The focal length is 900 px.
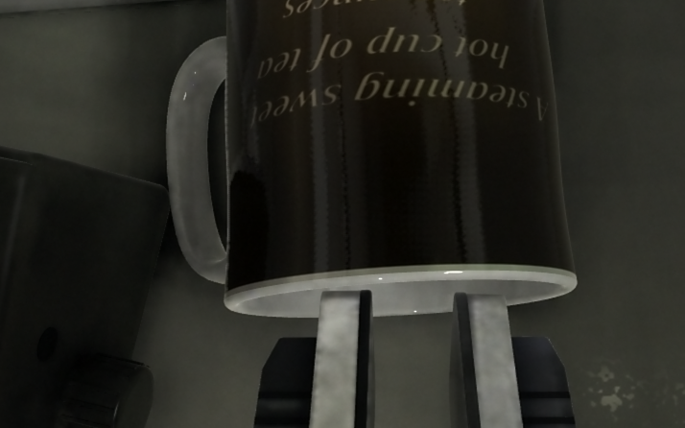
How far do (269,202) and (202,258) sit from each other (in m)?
0.07

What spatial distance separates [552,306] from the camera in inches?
10.51

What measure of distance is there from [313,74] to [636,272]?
0.401ft

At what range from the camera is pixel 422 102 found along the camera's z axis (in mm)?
196

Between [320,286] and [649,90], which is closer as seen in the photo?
[320,286]

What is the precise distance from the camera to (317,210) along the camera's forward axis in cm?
19.6

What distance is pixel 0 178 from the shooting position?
212mm

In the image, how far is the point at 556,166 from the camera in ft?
0.71

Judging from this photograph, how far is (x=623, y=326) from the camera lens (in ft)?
0.86

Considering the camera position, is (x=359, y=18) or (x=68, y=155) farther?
(x=68, y=155)

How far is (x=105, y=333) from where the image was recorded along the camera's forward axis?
26.5cm

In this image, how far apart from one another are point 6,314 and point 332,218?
0.08 meters

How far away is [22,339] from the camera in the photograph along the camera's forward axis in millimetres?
223

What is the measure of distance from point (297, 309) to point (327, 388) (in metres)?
0.16

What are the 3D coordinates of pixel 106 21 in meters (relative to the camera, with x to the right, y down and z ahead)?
(-0.079, -0.065, 0.310)

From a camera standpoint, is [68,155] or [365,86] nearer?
[365,86]

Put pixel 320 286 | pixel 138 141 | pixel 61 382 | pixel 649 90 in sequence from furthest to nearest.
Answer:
pixel 138 141, pixel 649 90, pixel 61 382, pixel 320 286

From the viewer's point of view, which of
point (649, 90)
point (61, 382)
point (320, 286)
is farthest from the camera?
point (649, 90)

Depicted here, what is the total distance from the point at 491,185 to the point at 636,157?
92mm

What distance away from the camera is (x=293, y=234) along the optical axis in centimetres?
19.8

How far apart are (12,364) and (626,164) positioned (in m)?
0.18

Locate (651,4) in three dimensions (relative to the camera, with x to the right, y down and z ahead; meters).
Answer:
(0.096, -0.065, 0.276)

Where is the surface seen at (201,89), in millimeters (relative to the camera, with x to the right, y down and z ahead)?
(-44, -39, 287)
